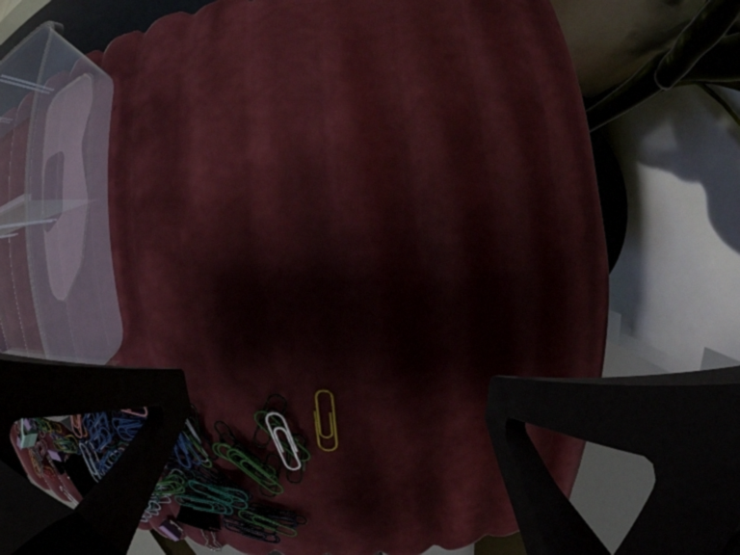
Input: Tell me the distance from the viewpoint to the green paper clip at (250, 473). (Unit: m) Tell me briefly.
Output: That's 0.111 meters.
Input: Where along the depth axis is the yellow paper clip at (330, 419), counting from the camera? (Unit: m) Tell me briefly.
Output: Roughly 0.116 meters.
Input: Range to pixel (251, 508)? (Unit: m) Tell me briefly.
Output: Maybe 0.119 meters.
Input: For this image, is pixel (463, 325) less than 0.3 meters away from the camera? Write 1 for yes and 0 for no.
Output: 1
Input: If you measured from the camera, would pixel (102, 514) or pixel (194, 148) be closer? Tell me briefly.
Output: Pixel (102, 514) is nearer the lens.
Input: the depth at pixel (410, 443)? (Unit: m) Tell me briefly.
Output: Roughly 0.121 meters.
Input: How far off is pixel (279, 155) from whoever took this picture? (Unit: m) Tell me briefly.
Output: It's about 0.105 meters away.
